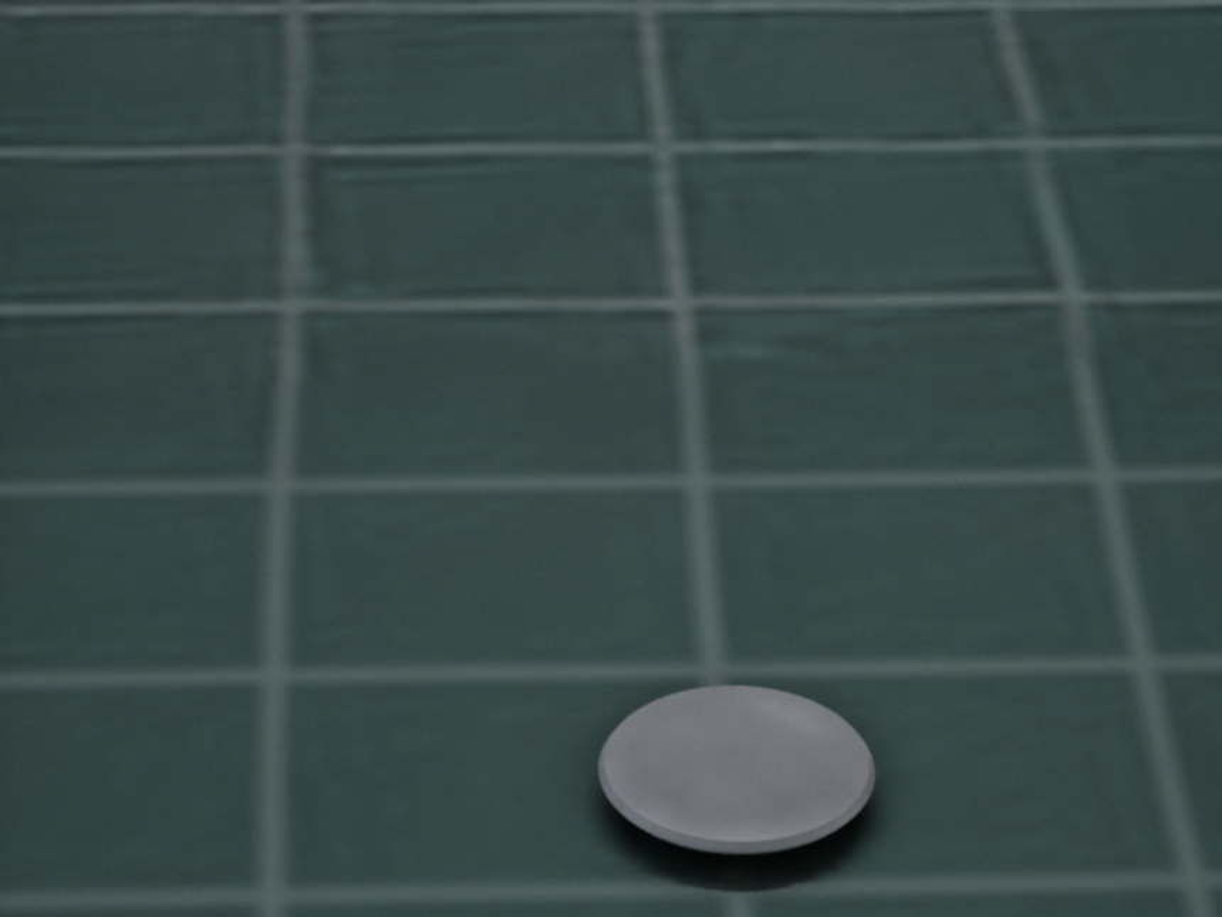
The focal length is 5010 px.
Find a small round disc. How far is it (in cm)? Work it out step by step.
Location: (685, 779)
Edge pixels: (598, 769), (874, 769)
Size in pixels = 874 - 598 = 276 px
True size ≈ 2.9 cm
Distance = focal length * true size / size in pixels = 5010 * 2.9 / 276 = 52.6 cm
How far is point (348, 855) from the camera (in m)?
0.513
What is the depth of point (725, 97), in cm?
64.7
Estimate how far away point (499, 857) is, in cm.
51.3
